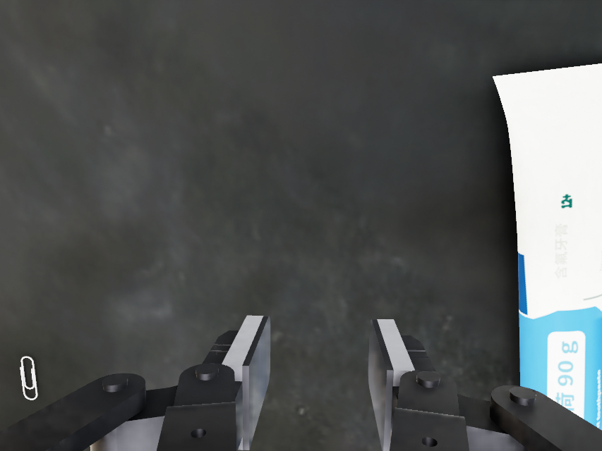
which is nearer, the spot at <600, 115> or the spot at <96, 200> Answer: The spot at <600, 115>
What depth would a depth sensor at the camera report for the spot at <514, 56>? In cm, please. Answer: 20.0 centimetres
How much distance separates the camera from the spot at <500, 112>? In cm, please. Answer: 20.7 centimetres
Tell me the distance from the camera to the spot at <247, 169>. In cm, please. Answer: 22.0 centimetres
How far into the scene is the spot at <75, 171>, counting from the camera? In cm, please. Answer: 22.4 centimetres
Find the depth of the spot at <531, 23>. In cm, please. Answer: 19.6 centimetres
